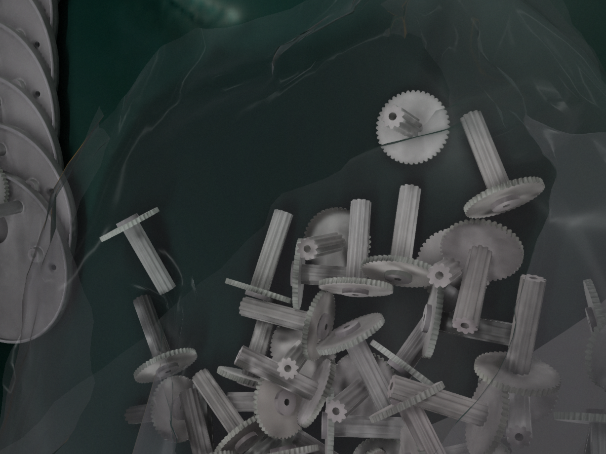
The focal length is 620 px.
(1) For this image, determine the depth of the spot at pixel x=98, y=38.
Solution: 8.6 in.
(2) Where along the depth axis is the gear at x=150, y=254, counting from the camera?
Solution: 8.0 in.
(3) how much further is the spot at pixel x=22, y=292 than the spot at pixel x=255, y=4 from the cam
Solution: 1.3 in.
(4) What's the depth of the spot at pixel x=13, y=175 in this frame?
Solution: 8.6 in.
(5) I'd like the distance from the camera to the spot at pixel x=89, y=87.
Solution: 8.7 in.
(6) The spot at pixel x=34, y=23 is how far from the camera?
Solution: 8.5 in.
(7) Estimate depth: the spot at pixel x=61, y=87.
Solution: 8.8 in.
